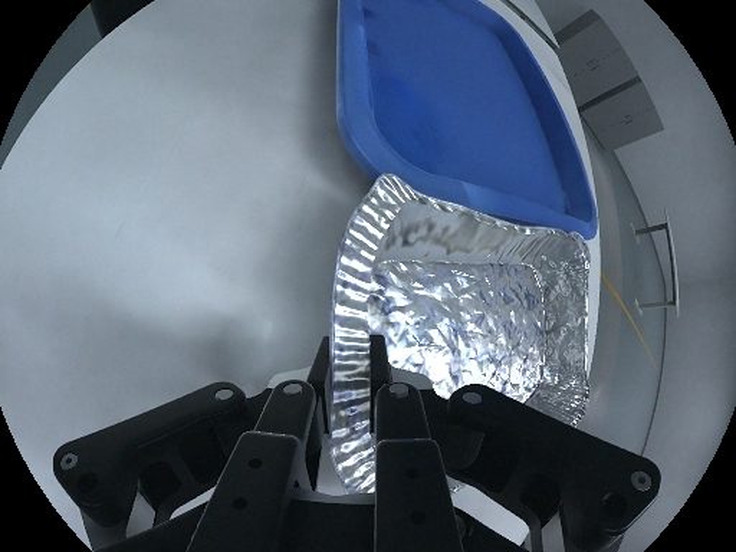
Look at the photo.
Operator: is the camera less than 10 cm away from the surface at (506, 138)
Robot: No
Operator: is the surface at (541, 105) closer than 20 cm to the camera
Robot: No
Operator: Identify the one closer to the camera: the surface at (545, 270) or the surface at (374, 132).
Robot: surface at (374, 132)
